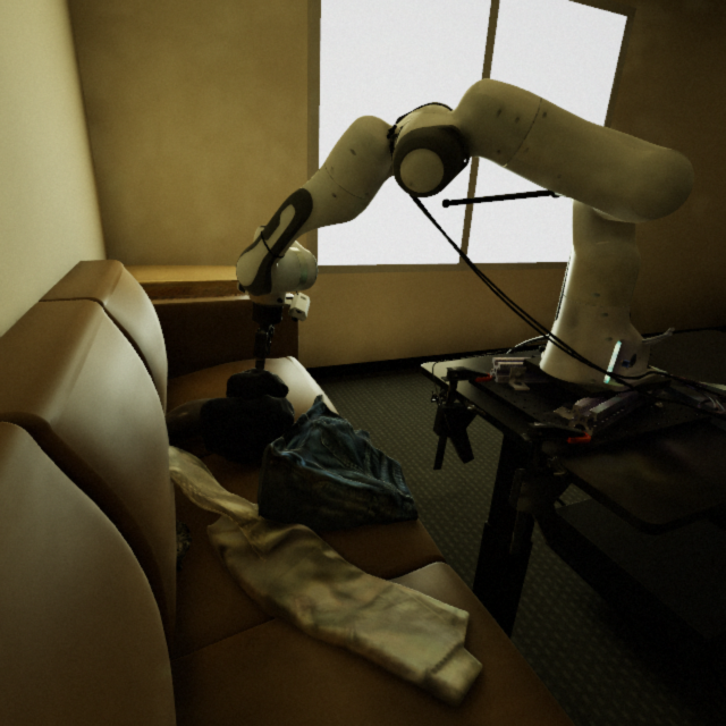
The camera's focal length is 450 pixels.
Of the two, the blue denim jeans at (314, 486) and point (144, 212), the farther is point (144, 212).
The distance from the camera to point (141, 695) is 42.3 centimetres.
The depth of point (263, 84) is 208.4 centimetres.
